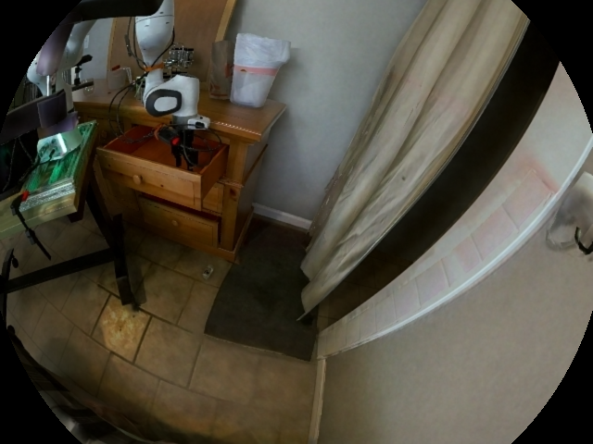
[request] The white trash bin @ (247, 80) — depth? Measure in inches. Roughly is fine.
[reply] ~29 inches
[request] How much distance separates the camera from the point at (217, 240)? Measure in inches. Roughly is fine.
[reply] ~45 inches
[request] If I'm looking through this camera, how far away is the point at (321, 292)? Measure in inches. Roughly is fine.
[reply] ~38 inches
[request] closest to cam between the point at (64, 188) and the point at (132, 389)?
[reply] the point at (64, 188)
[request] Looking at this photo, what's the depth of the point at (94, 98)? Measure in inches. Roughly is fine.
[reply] ~24 inches
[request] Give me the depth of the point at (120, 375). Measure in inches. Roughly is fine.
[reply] ~24 inches
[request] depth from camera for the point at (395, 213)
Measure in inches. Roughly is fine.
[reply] ~23 inches
